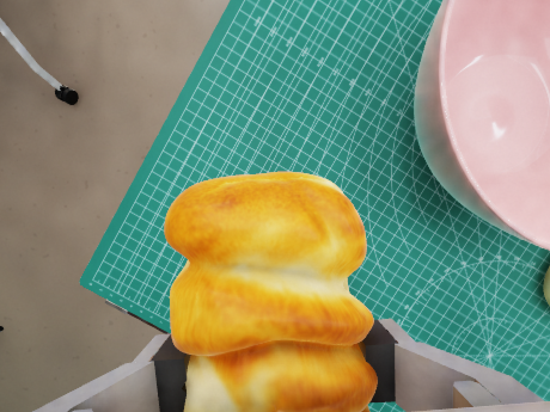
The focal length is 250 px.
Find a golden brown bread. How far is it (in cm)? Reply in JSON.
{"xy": [240, 235], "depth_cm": 6.0}
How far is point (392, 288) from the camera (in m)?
0.227
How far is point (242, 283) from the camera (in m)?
0.063
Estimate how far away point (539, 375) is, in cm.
23.8
